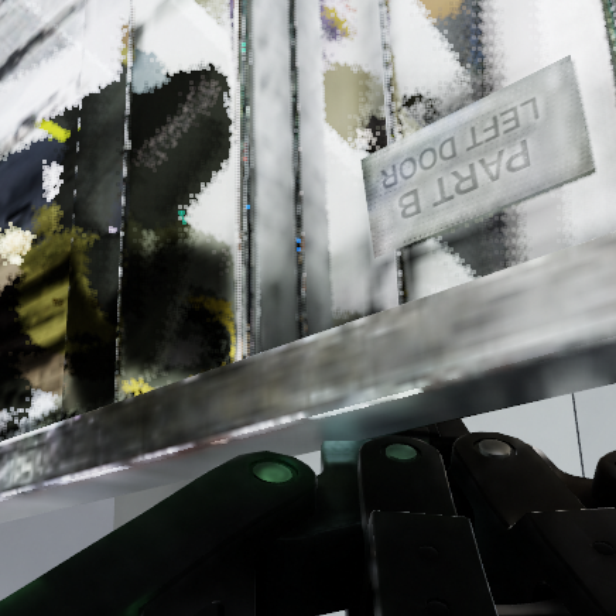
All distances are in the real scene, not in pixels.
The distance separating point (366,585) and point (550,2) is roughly 0.08m.
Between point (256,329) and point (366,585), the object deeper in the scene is point (256,329).
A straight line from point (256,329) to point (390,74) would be 0.04m long.
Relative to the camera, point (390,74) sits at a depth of 0.13m.
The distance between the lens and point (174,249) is 0.15m.
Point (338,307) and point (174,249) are 0.03m apart.
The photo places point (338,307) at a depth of 0.14m.
